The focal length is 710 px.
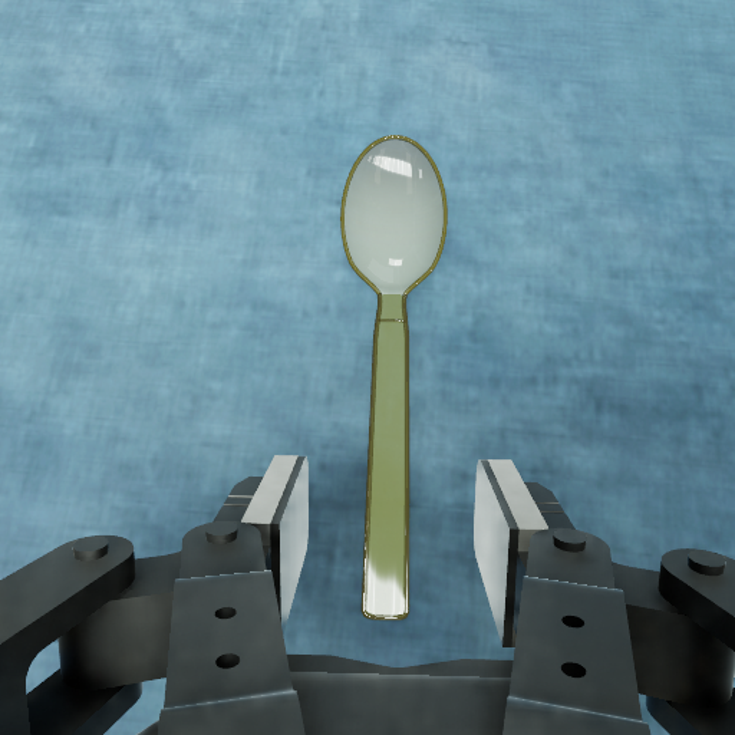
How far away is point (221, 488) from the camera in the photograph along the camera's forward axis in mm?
190

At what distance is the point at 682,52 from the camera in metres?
0.236

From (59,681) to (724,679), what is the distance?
0.097 metres

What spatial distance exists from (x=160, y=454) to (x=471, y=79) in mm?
154

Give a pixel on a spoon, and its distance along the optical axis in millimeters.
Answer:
(405, 243), 213 millimeters

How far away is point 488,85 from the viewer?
0.762 feet

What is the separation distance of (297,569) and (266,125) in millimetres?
147

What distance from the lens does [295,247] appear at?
21.3 centimetres

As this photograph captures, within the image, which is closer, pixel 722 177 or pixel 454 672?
pixel 454 672

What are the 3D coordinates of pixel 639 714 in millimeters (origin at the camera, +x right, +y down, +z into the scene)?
(25, 32, 66)

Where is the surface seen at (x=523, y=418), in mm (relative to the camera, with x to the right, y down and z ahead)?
(43, 14, 195)

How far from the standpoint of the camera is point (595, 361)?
0.201m

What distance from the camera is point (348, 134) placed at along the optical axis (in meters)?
0.226

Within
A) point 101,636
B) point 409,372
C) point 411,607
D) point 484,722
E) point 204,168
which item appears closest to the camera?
point 484,722

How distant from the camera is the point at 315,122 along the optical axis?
0.228m

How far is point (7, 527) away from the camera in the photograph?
0.614 feet

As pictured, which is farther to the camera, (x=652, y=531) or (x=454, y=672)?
(x=652, y=531)

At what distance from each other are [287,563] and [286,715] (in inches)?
2.66
